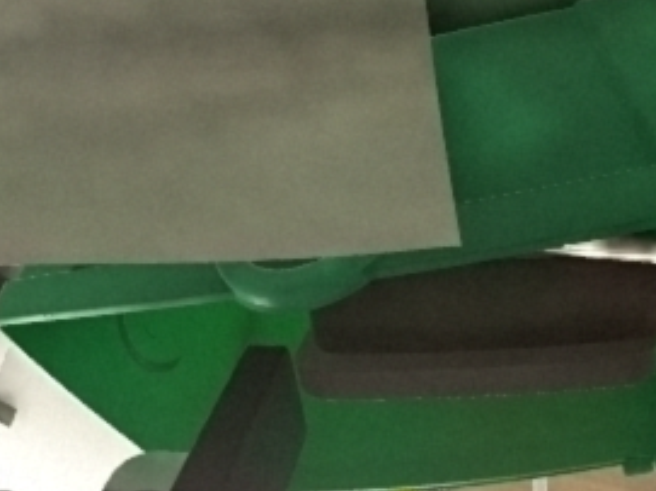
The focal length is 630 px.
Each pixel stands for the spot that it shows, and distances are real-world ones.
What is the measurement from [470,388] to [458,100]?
1.86 inches

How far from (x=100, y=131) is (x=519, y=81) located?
0.07 metres

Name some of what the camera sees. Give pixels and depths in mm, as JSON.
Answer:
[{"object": "rectangular block", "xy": [330, 373], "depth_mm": 97}]

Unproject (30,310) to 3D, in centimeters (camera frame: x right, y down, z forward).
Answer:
(-5.4, 1.2, 10.5)

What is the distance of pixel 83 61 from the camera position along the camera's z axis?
0.368 ft

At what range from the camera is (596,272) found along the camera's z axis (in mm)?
85

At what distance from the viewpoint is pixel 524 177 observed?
0.272 feet

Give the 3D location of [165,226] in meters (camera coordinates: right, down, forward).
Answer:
(-0.024, -0.002, 0.091)

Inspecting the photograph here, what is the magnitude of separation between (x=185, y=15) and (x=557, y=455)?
11.6cm

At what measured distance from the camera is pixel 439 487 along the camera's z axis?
0.14 m

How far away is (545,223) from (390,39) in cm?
4.6

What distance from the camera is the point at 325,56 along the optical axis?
0.10 metres

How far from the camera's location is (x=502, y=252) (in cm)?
7.4

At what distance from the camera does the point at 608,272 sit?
8.5cm

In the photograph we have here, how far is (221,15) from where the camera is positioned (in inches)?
4.19
